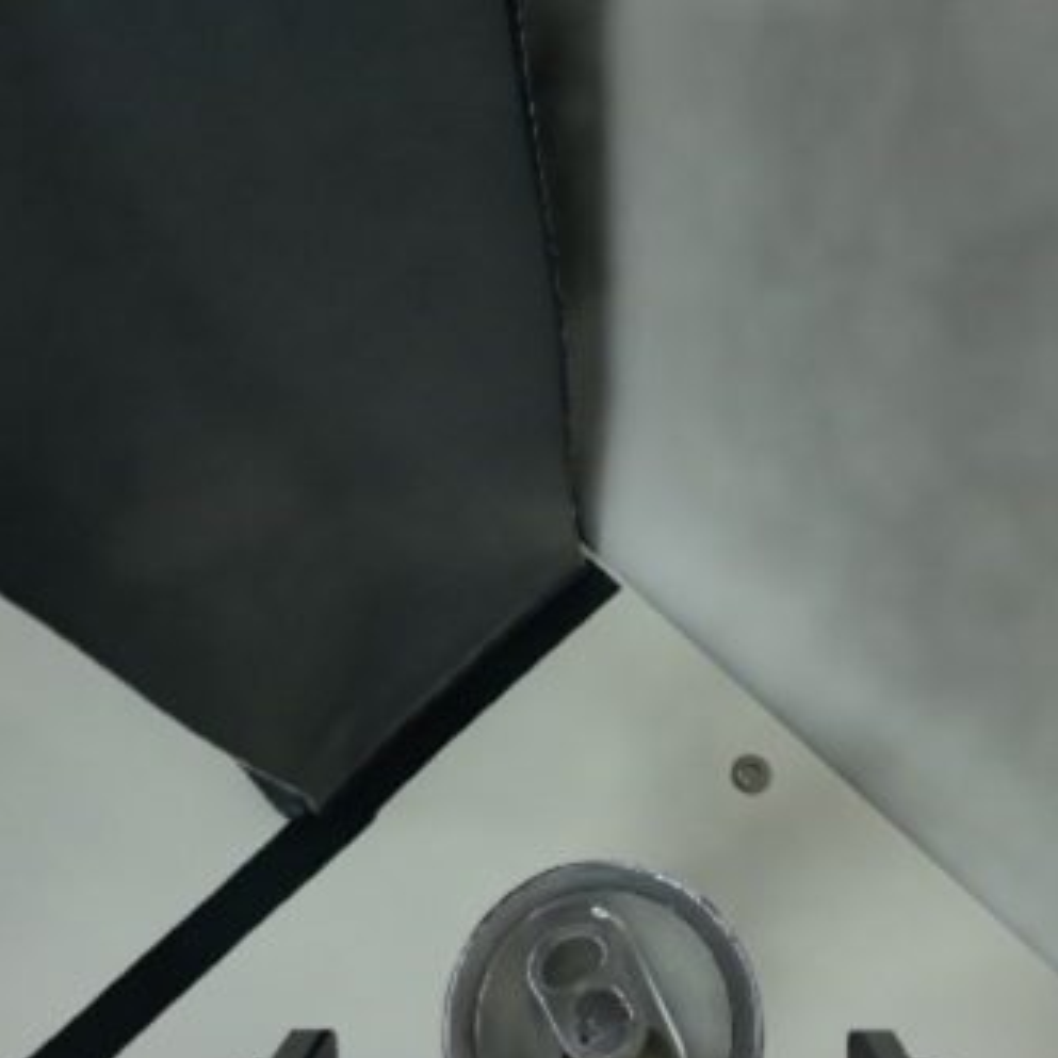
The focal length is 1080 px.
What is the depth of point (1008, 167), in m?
0.143
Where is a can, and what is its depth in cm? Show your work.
Pixel: (605, 1027)
Edge pixels: (444, 1005), (763, 1005)
Apparent span = 763 − 444 = 319 px
Actual span ≈ 5.4 cm
Distance from the camera = focal length × actual span / apparent span = 1080 × 5.4 / 319 = 18.3 cm
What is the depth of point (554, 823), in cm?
34.9
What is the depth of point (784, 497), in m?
0.252
